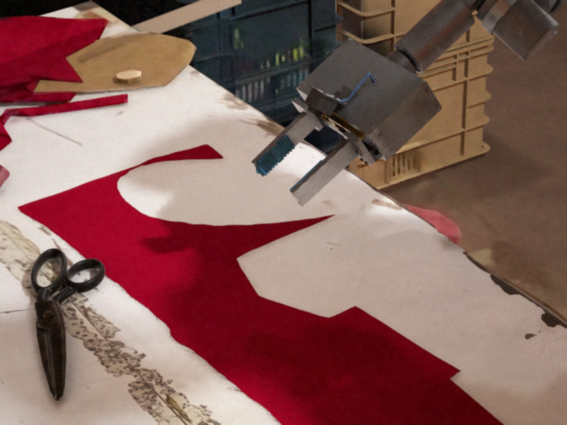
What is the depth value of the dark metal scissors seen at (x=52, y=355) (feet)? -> 4.6 feet
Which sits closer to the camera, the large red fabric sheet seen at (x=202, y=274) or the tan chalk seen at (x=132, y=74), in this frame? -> The large red fabric sheet
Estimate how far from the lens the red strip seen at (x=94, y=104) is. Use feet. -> 6.3 feet
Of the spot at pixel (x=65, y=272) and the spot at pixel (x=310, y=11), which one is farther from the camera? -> The spot at pixel (x=310, y=11)
